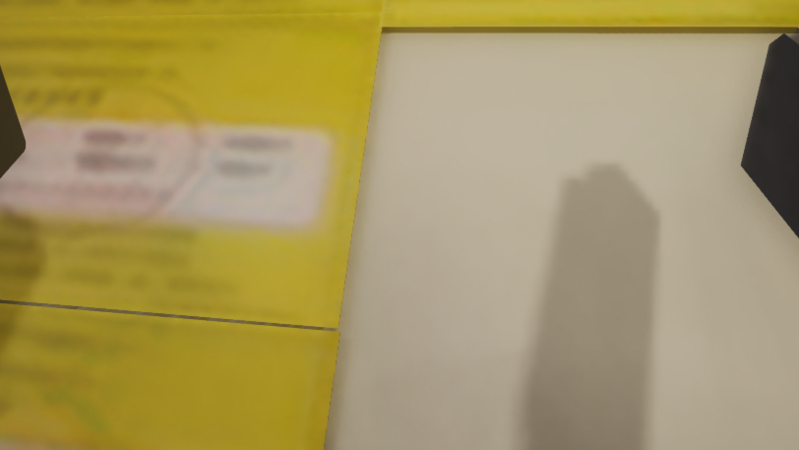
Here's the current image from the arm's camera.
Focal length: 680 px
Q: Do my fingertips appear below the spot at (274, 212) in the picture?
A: No
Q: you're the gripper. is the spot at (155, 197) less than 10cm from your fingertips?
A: Yes
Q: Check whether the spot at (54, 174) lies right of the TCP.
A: No
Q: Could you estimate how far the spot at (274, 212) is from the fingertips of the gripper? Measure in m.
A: About 0.043m
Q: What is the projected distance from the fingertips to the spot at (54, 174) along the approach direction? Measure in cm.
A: About 3.5cm
